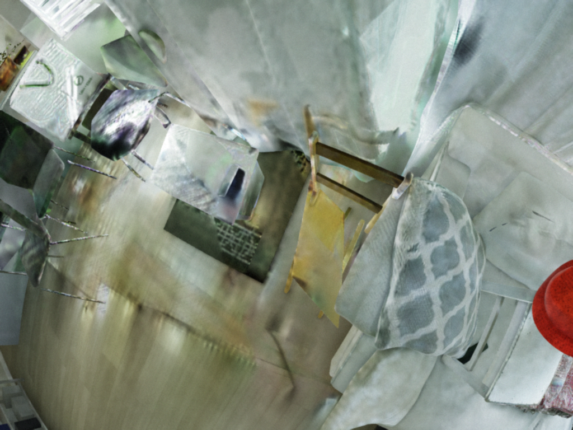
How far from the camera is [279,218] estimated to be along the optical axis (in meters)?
1.30

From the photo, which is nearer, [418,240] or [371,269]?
[418,240]

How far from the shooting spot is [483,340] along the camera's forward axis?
0.51 m

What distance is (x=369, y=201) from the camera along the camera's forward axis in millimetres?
708

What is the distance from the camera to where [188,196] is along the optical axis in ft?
3.49

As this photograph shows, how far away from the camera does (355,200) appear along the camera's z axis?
752 mm

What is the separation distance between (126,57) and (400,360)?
1.51 meters

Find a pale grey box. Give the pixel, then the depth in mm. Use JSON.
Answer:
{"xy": [226, 177], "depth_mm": 1030}

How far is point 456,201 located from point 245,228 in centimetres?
101.3

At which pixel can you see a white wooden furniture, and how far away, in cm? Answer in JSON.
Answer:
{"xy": [538, 360], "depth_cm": 36.0}

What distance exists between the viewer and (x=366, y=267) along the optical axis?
573 millimetres

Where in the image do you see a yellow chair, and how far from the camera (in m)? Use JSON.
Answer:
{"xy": [320, 244], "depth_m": 0.893}

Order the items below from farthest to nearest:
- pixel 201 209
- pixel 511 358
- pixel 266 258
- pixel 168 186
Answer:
pixel 266 258 → pixel 168 186 → pixel 201 209 → pixel 511 358

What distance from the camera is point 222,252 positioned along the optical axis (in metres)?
1.32

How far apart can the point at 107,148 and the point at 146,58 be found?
0.53m

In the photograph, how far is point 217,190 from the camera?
3.396 feet

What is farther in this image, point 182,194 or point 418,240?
point 182,194

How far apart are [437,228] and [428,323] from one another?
0.21 metres

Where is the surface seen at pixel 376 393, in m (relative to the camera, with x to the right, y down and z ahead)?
(0.214, 0.425, 0.489)

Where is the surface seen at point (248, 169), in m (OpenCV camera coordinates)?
(-0.155, -0.184, 1.026)
